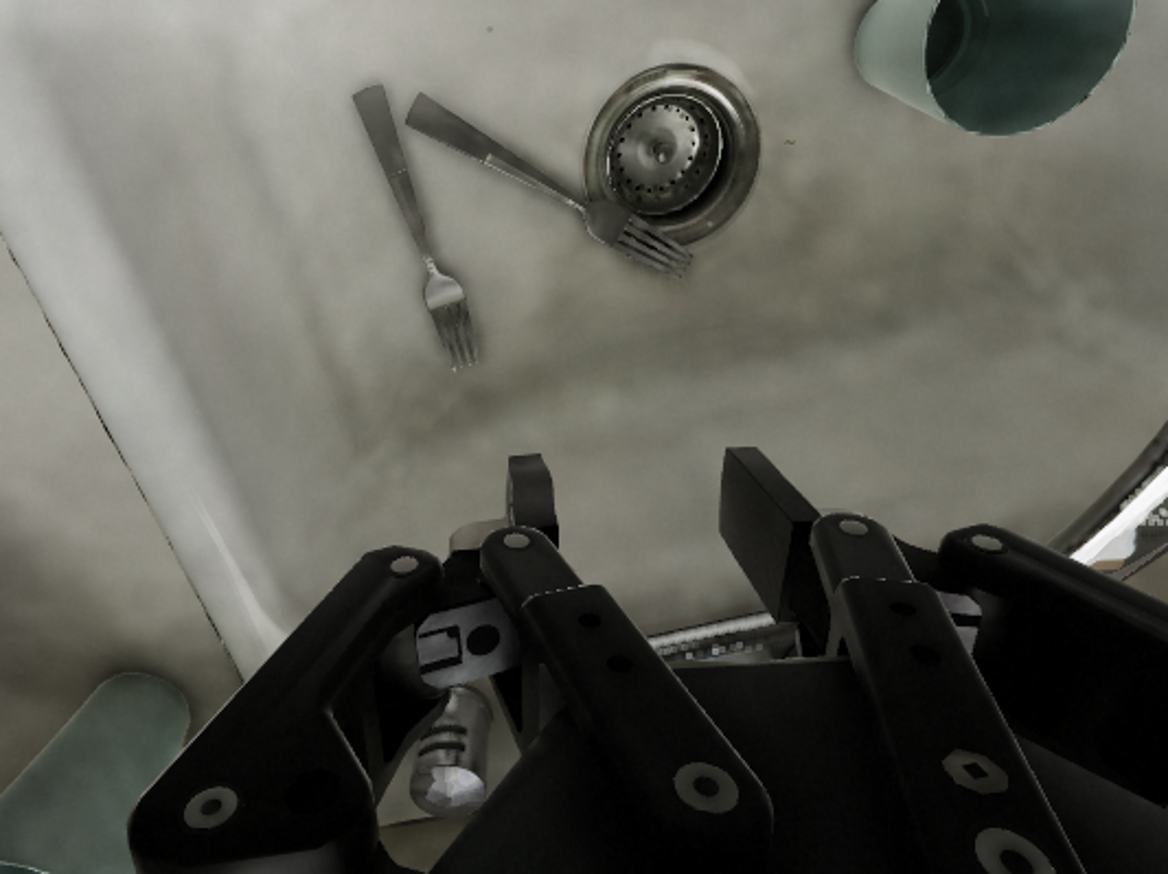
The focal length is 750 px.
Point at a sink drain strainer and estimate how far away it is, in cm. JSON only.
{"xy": [662, 156], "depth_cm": 50.0}
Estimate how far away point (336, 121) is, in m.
0.474
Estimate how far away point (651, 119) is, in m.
0.502
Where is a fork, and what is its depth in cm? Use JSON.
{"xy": [393, 158], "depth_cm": 47.6}
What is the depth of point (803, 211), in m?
0.494
